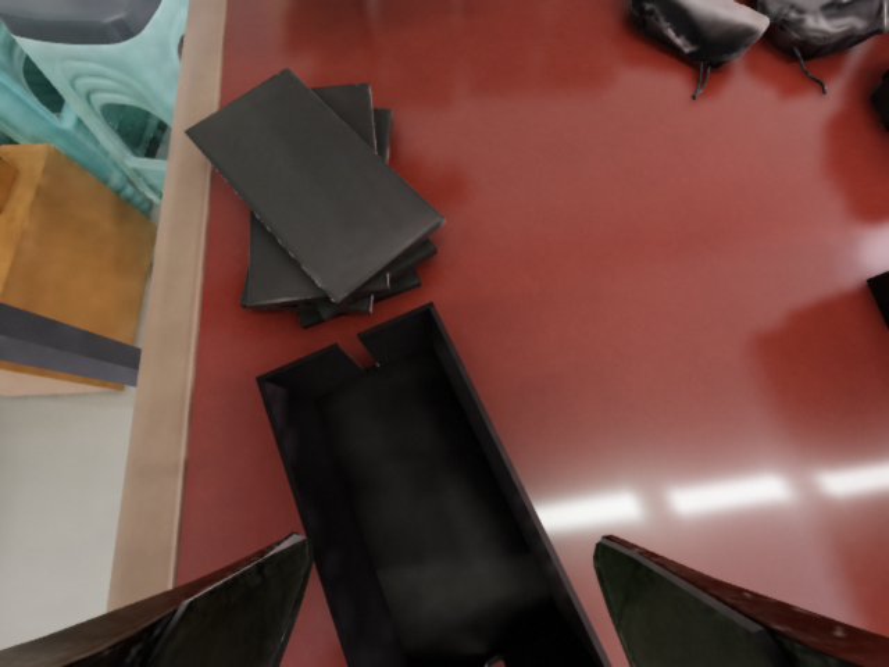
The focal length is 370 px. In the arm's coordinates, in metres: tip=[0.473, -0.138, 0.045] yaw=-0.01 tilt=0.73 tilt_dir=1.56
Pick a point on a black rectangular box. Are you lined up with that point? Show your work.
Black rectangular box: at (445, 575)
Where the gripper would land, going straight down: (446, 487)
Gap right in the image ≈ -0.001 m
Gap up in the image ≈ -0.047 m
Image right, in the arm's axes = (cos(yaw), sin(yaw)) = (cos(-0.01), sin(-0.01)) = (1.000, -0.010)
Image up, in the arm's axes = (-sin(yaw), cos(yaw)) = (0.010, 1.000)
Move = gap right × image right + gap up × image up = -0.001 × (1.000, -0.010) + (-0.047) × (0.010, 1.000) = (-0.001, -0.047) m
Target = tip + move = (0.473, -0.138) + (-0.001, -0.047) = (0.472, -0.185) m
Length of the move = √((-0.001)² + (-0.047)²) = 0.047 m
Lined up (within 0.02 m)? 0.047 ≥ 0.02, so no
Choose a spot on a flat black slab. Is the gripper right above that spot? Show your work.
Flat black slab: at (279, 181)
Where the gripper would land, going straight down: (446, 487)
Gap right in the image ≈ -0.110 m
Gap up in the image ≈ 0.190 m
Image right, in the arm's axes = (cos(yaw), sin(yaw)) = (cos(-0.01), sin(-0.01)) = (1.000, -0.010)
Image up, in the arm's axes = (-sin(yaw), cos(yaw)) = (0.010, 1.000)
Move = gap right × image right + gap up × image up = -0.110 × (1.000, -0.010) + 0.190 × (0.010, 1.000) = (-0.108, 0.191) m
Target = tip + move = (0.473, -0.138) + (-0.108, 0.191) = (0.365, 0.053) m
Length of the move = √((-0.108)² + 0.191²) = 0.219 m
Lined up (within 0.02 m)? 0.219 ≥ 0.02, so no
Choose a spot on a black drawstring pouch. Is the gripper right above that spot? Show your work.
Black drawstring pouch: at (710, 39)
Where the gripper would land, going straight down: (446, 487)
Gap right in the image ≈ 0.230 m
Gap up in the image ≈ 0.363 m
Image right, in the arm's axes = (cos(yaw), sin(yaw)) = (cos(-0.01), sin(-0.01)) = (1.000, -0.010)
Image up, in the arm's axes = (-sin(yaw), cos(yaw)) = (0.010, 1.000)
Move = gap right × image right + gap up × image up = 0.230 × (1.000, -0.010) + 0.363 × (0.010, 1.000) = (0.234, 0.361) m
Target = tip + move = (0.473, -0.138) + (0.234, 0.361) = (0.707, 0.223) m
Length of the move = √(0.234² + 0.361²) = 0.430 m
Lined up (within 0.02 m)? 0.430 ≥ 0.02, so no
